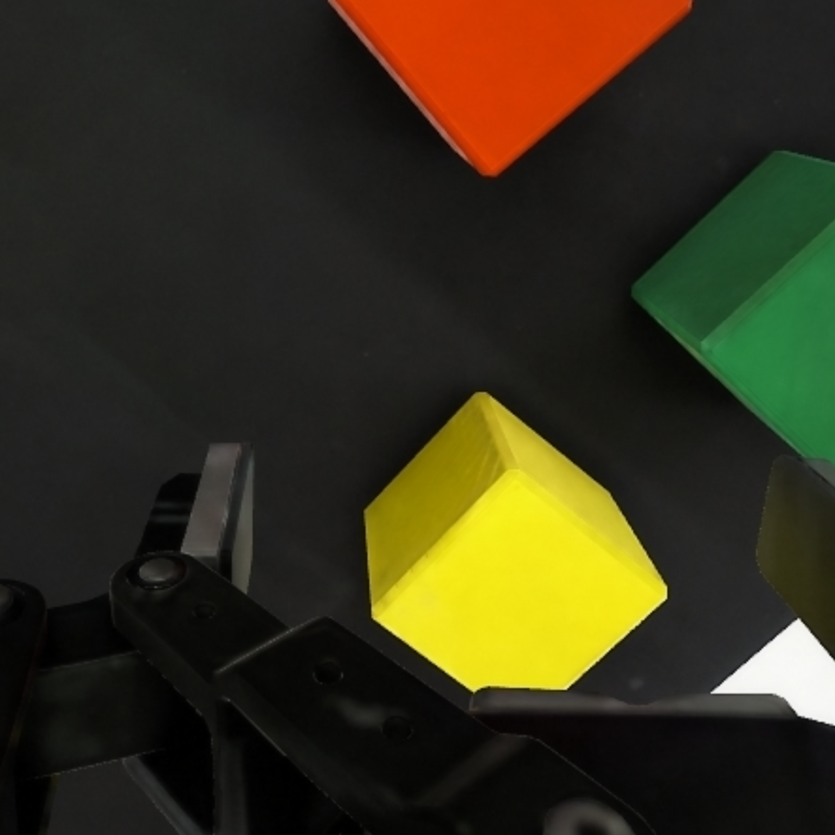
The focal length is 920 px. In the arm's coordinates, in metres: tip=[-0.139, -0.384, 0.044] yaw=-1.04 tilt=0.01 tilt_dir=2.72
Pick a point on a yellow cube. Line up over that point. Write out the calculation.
Yellow cube: pixel (500, 577)
Where the gripper would land: (440, 327)
Offset right in the image ≈ 0.010 m
Offset up in the image ≈ -0.043 m
Image right, in the arm's axes = (cos(yaw), sin(yaw)) = (cos(-1.04), sin(-1.04)) = (0.506, -0.862)
Image up, in the arm's axes = (-sin(yaw), cos(yaw)) = (0.862, 0.506)
Move = offset right · image right + offset up · image up = 0.010 · (0.506, -0.862) + (-0.043) · (0.862, 0.506) = (-0.032, -0.030) m
Target = tip + move = (-0.139, -0.384) + (-0.032, -0.030) = (-0.171, -0.414) m
Distance to move = √((-0.032)² + (-0.030)²) = 0.044 m
Lined up before moving (within 0.02 m)? 0.044 ≥ 0.02, so no
